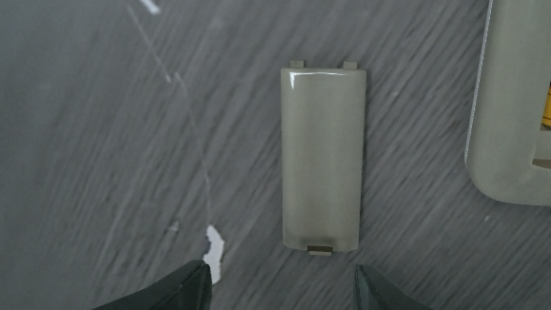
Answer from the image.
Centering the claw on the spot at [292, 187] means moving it 0.1 in to the right and 0.9 in up.
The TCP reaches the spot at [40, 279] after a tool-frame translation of 3.4 in to the left, 0.9 in down and 1.4 in forward.
